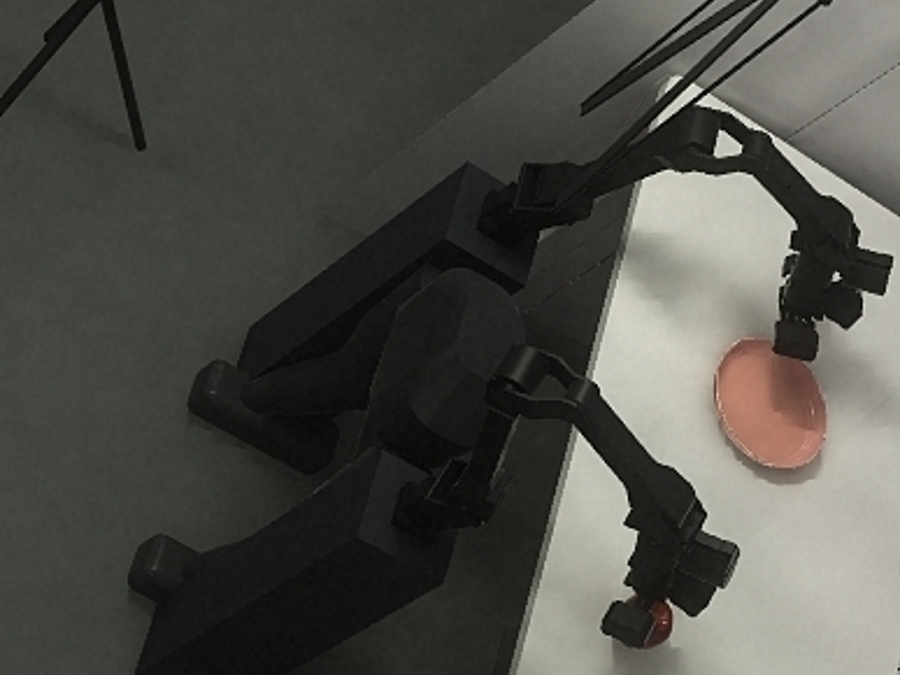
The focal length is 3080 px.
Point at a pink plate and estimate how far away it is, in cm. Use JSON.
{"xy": [756, 422], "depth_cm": 441.6}
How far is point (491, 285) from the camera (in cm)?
428.4
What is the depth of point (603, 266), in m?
5.069
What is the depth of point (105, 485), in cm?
460.6
